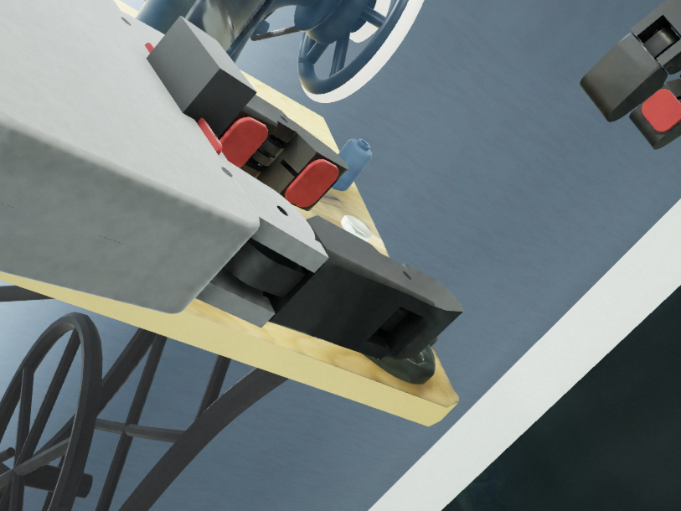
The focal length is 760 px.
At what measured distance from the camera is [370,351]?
370 millimetres

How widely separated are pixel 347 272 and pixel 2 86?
15.9 cm

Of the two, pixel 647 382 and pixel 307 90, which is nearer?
pixel 307 90

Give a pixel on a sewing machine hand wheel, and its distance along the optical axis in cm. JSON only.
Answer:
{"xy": [350, 18], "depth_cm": 50.9}

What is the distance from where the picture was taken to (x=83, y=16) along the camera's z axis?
29.5 centimetres

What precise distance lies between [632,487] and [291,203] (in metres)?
0.634

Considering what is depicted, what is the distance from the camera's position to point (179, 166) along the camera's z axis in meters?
0.245

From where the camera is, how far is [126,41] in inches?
12.31

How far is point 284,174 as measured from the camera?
1.505 feet

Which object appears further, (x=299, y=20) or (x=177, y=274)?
(x=299, y=20)

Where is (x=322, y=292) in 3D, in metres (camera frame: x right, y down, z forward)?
(-0.008, 0.016, 0.317)

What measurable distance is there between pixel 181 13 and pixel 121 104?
0.263m

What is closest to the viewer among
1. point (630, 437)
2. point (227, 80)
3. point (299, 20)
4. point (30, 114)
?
point (30, 114)

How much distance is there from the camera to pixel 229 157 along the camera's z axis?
1.349ft

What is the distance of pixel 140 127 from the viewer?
0.246m

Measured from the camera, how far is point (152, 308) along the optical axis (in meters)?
0.257

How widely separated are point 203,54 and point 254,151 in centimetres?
12.7

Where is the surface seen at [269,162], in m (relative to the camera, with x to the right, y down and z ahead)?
(-0.042, -0.055, 0.452)
